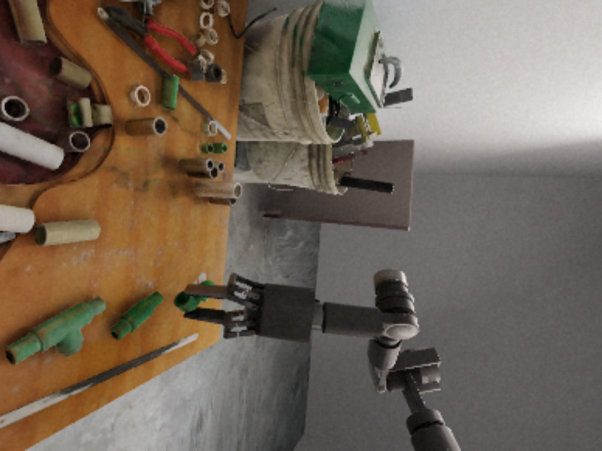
**Taking depth into account, what's the distance between the green tee fitting at pixel (61, 337) and the point at (155, 81)? Use a full sentence.**
A string stretched from the green tee fitting at pixel (61, 337) to the point at (155, 81) would measure 36.0 centimeters.

**Is the gap between the camera and the white pipe at pixel (27, 144) smaller than 70 centimeters? True or false?**
True.

**How far from the camera would you say the green tee fitting at pixel (61, 337) is? Use a full sentence.**
The green tee fitting at pixel (61, 337) lies at roughly 34.3 centimeters from the camera.

**I'm trying to figure out if the red handled pliers at pixel (138, 28) or the green toolbox at pixel (346, 36) is closer to the camera. Which? Use a full sentence.**
Comparing how far the red handled pliers at pixel (138, 28) and the green toolbox at pixel (346, 36) are from the camera, the nearer is the red handled pliers.

